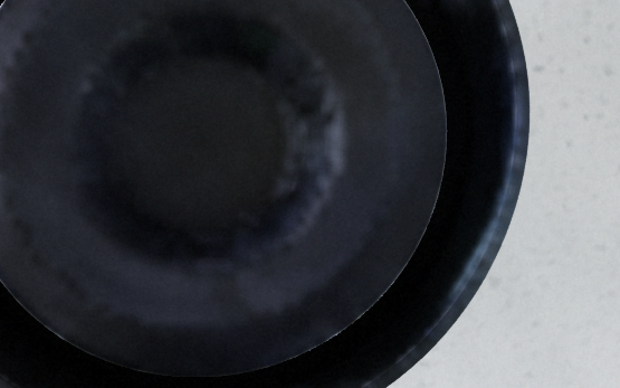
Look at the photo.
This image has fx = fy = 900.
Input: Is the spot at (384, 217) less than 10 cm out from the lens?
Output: No
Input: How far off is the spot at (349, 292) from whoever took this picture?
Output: 17.9 cm
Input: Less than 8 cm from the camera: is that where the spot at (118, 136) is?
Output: No
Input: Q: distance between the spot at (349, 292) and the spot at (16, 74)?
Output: 8.0 cm
